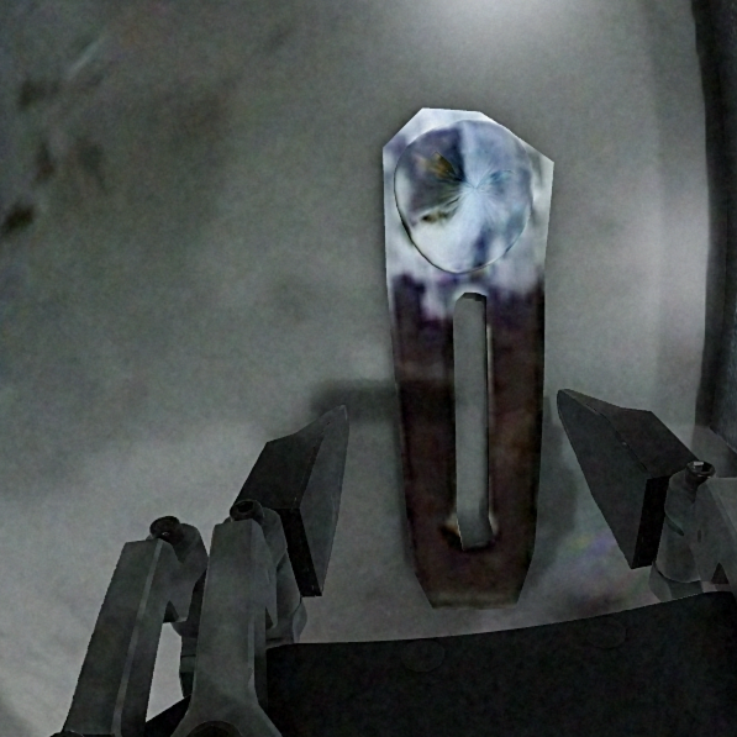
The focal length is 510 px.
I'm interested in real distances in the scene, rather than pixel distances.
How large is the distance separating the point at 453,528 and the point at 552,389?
55 millimetres

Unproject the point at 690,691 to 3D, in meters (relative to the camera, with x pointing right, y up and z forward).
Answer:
(0.030, -0.031, 0.035)

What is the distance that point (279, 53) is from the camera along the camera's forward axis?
0.395ft

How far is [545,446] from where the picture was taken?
150 millimetres

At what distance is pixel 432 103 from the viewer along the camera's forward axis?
122 millimetres

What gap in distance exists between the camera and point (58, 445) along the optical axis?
0.17 metres

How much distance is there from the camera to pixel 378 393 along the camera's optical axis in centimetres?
14.9

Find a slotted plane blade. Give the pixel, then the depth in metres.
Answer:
(484, 182), 0.118 metres

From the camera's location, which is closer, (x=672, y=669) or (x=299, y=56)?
(x=672, y=669)

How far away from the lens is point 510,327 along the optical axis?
0.441ft

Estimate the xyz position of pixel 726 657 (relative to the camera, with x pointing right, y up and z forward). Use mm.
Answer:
(36, -29, 37)

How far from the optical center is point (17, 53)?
0.12m

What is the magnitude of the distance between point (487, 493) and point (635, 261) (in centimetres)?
8.5

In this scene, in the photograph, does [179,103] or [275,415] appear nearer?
[179,103]

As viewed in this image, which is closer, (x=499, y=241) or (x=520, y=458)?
(x=499, y=241)

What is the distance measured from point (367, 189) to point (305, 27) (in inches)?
1.98

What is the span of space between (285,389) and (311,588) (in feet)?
0.24

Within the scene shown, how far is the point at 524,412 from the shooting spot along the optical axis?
0.14m
